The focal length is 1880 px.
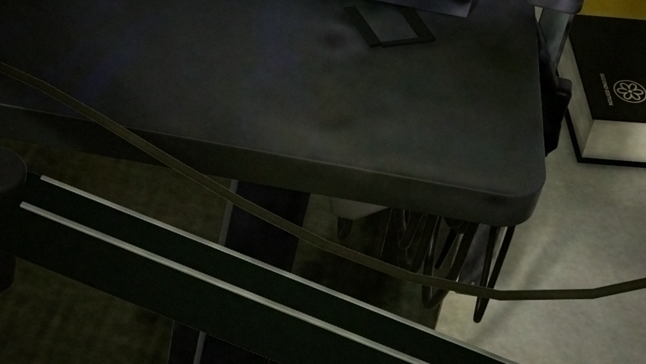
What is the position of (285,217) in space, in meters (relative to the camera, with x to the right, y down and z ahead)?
(-0.026, 0.024, 1.272)

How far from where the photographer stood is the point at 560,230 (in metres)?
1.343

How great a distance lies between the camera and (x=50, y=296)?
1810 mm

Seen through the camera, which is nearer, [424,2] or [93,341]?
[424,2]

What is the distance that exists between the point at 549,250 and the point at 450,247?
0.142 meters

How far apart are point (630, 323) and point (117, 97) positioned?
1.674 ft

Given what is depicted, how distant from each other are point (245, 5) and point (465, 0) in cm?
11.9

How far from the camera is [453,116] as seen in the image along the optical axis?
94.7 centimetres

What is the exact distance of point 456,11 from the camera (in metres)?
1.008

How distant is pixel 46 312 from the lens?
1.794m

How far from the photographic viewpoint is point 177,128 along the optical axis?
89.8 cm

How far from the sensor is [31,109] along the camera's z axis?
2.913 ft

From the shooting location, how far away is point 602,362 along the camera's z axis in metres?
1.255

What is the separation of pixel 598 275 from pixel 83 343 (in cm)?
62.8

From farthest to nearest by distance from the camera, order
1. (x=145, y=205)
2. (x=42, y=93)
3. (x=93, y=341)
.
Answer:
(x=145, y=205)
(x=93, y=341)
(x=42, y=93)

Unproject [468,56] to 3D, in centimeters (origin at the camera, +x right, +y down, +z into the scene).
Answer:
(7.7, -6.6, 98.7)

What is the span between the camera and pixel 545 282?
4.267 feet

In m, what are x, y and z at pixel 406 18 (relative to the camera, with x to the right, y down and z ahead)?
(0.045, -0.087, 0.997)

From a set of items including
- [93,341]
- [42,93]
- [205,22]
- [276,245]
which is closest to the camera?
[42,93]

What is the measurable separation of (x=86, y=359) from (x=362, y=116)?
2.902 ft

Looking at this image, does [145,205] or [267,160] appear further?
[145,205]

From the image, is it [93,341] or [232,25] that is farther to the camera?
[93,341]

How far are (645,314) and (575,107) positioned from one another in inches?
7.85
